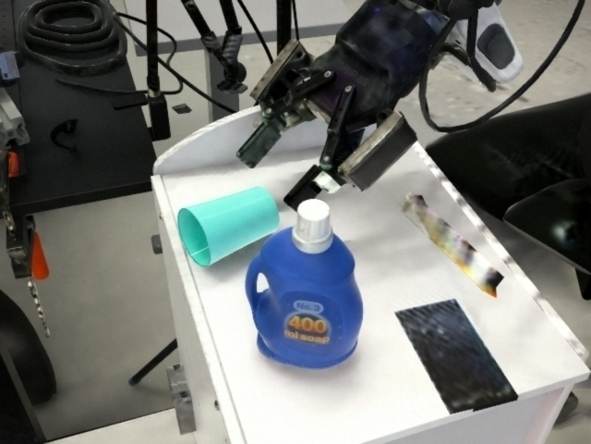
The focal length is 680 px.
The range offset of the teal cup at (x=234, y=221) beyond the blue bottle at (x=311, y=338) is 84 mm.
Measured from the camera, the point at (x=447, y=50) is 492 mm away.
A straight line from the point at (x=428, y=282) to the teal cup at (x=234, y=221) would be 157 mm long.
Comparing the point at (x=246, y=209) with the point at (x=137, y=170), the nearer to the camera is the point at (x=246, y=209).
